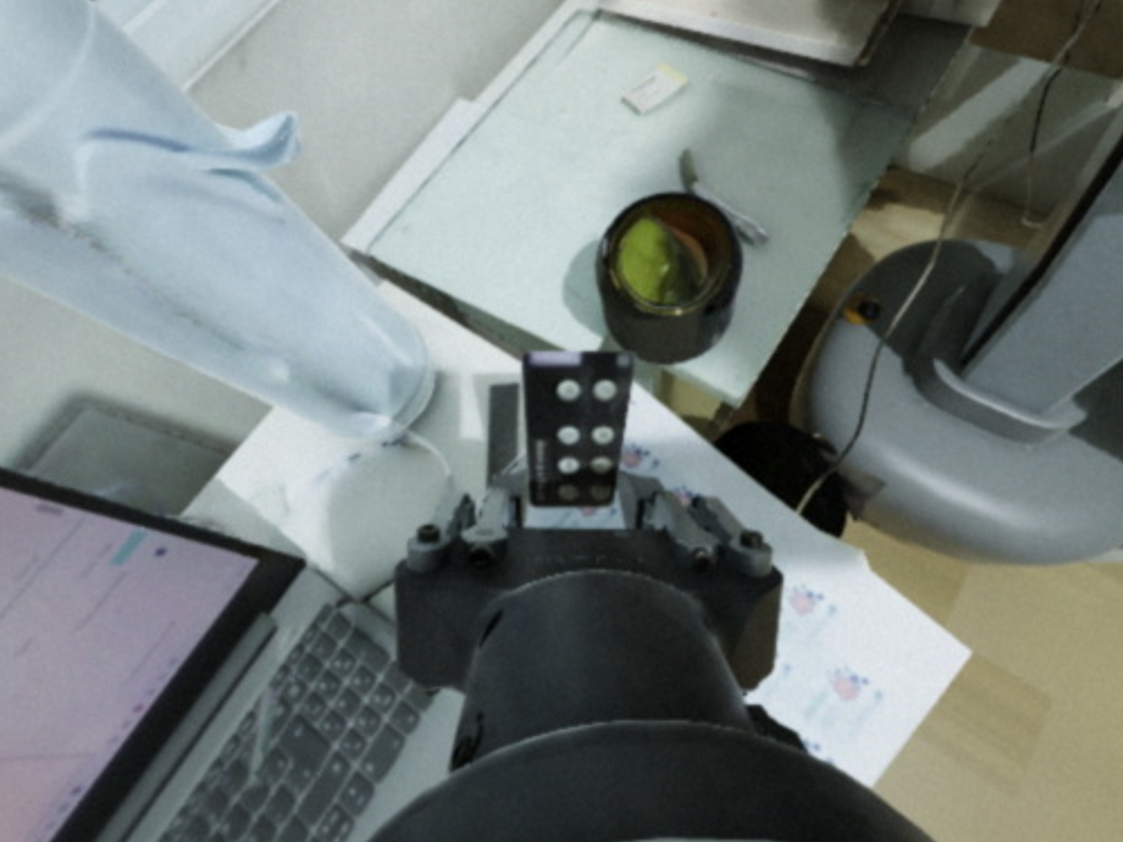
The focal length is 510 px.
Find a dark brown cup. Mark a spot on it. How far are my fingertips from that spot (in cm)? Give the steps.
Where the fingertips would meet: pixel (573, 478), depth ≈ 23.8 cm
Dark brown cup: pixel (689, 296), depth ≈ 32.2 cm
Forward = object depth − fingertip depth = 32.2 − 23.8 = 8.4 cm
Right of the fingertips ≈ 7.4 cm
Down from the fingertips ≈ -10.3 cm
Straight-line distance = √(forward² + right² + down²) = √(8.4² + 7.4² + (-10.3)²) = 15.2 cm
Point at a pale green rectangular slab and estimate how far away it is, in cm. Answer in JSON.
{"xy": [563, 160], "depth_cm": 50.1}
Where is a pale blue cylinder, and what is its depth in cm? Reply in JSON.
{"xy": [5, 61], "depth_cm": 15.7}
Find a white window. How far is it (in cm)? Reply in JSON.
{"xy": [190, 14], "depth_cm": 34.6}
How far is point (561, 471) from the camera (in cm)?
23.6
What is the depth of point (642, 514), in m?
0.179
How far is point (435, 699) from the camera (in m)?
0.336
